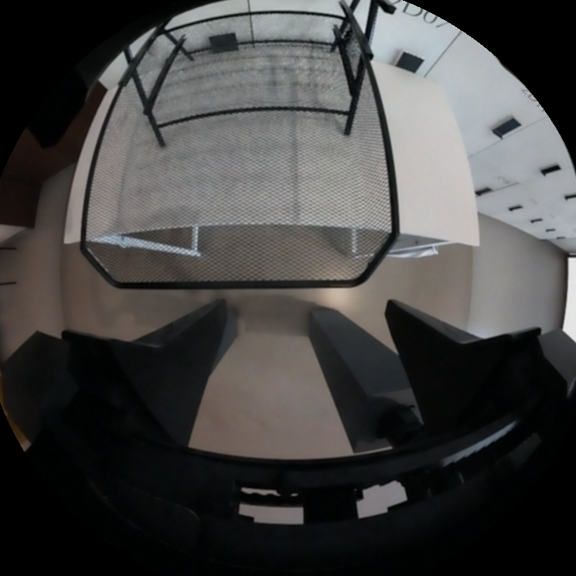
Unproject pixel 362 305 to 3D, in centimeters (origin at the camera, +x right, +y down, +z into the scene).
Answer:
(38.3, 8.6, 104.8)

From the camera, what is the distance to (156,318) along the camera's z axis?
1030mm

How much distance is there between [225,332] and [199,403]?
0.782m

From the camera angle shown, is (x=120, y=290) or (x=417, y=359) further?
(x=120, y=290)

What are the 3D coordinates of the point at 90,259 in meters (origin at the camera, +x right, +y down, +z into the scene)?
(-0.182, -0.027, 0.137)

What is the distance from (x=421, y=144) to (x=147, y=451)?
0.446 metres

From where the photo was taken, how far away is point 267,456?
1117 mm

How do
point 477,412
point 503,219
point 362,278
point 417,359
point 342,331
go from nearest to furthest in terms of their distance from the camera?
point 477,412, point 417,359, point 362,278, point 342,331, point 503,219

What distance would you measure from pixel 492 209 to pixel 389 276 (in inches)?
36.98

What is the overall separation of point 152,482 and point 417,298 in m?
1.278

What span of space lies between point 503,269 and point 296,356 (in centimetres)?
170.6

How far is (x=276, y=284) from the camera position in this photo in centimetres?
16.8

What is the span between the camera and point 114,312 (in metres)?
1.021

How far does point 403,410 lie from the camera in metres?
0.279

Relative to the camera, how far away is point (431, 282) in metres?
1.049

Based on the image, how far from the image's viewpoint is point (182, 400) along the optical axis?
2.56 inches

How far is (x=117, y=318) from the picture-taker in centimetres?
102.4

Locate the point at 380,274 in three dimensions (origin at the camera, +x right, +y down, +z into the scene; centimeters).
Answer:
(47.5, -7.3, 103.8)

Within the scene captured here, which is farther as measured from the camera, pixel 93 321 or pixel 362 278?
pixel 93 321

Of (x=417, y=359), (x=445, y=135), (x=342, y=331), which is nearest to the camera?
(x=417, y=359)

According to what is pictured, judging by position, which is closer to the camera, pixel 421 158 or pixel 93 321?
pixel 421 158

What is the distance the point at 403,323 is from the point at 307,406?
1.195 meters

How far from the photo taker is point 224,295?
40.51 inches
